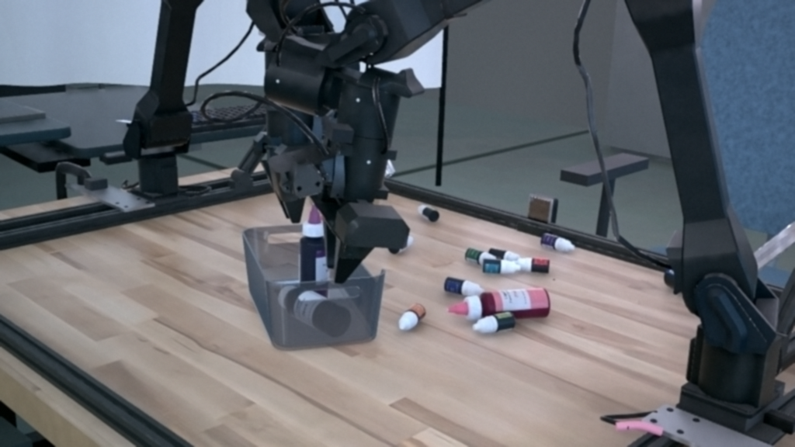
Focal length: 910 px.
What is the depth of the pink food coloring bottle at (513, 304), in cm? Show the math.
True span ≈ 8.1 cm
Edge pixels: (481, 307), (550, 302)
Span in pixels = √((550 - 481)² + (307 - 302)²) = 69 px
Depth = focal length · true span / span in pixels = 910 · 8.1 / 69 = 106.8 cm
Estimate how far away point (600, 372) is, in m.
0.933
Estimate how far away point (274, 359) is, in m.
0.937
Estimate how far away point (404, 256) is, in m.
1.257
